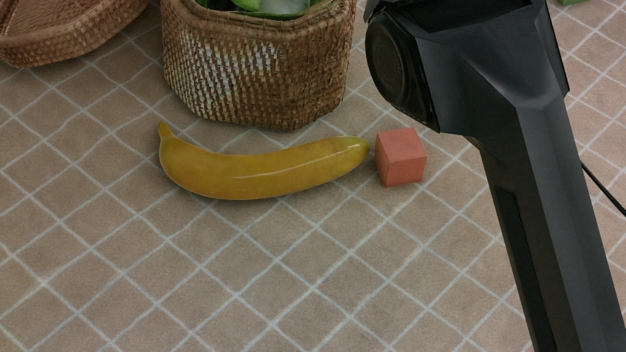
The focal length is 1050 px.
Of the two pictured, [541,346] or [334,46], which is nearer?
[541,346]

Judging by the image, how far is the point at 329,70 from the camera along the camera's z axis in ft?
2.98

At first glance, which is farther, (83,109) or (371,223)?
(83,109)

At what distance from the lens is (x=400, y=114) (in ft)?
3.14

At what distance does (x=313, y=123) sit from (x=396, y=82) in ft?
1.11

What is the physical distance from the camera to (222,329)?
2.631 feet

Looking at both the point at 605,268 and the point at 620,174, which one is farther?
the point at 620,174

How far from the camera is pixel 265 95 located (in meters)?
0.90

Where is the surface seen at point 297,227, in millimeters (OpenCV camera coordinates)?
(-13, 42, 869)

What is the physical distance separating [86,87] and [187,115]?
100 millimetres

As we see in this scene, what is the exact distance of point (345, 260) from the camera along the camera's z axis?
0.85 meters

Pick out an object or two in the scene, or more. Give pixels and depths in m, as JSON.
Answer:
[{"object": "yellow banana", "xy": [202, 178], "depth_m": 0.864}, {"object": "brown woven basket", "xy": [311, 66], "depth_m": 0.889}, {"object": "salmon pink block", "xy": [398, 151], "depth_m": 0.885}]

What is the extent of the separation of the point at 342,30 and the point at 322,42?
0.02 metres

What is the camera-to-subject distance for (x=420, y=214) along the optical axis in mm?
886

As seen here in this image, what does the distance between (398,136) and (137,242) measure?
0.24 meters

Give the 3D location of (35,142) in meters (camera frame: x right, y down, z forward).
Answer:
(-0.243, -0.030, 0.914)

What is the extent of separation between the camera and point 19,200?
2.858ft

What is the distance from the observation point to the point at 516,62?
0.58 m
